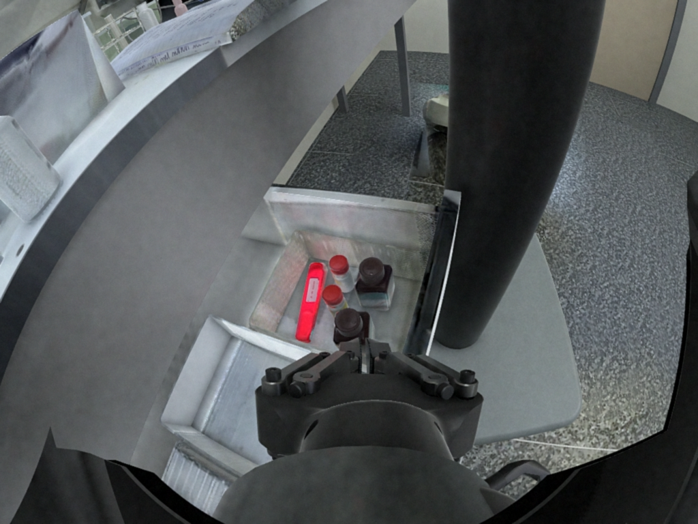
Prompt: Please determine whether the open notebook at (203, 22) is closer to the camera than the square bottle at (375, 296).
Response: yep

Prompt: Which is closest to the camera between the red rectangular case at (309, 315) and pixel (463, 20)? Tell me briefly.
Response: The closer one is pixel (463, 20).

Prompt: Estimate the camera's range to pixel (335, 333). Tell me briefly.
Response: Estimated at 336 millimeters.

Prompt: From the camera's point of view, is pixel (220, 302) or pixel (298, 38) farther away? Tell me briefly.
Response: Probably pixel (220, 302).

